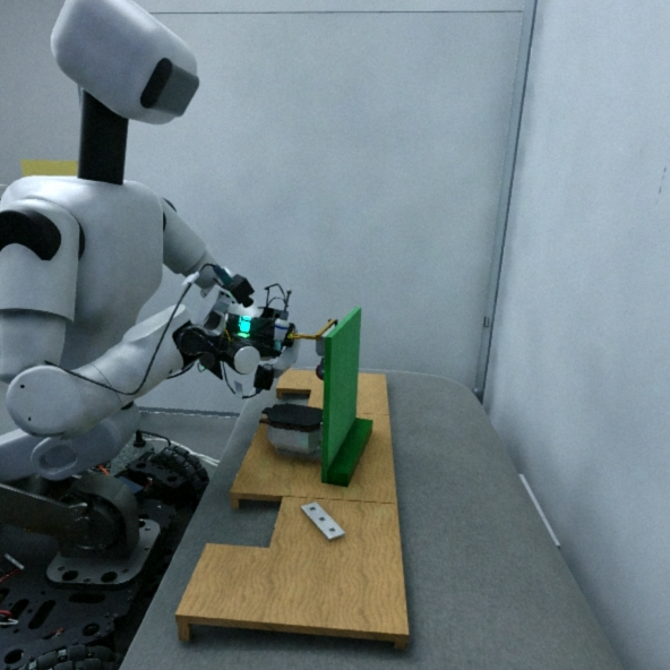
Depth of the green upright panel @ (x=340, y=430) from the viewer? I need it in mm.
827
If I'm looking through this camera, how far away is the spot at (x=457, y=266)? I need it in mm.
1495
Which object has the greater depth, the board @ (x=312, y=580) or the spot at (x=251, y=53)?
spot at (x=251, y=53)
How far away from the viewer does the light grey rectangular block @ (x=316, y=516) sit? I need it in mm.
686
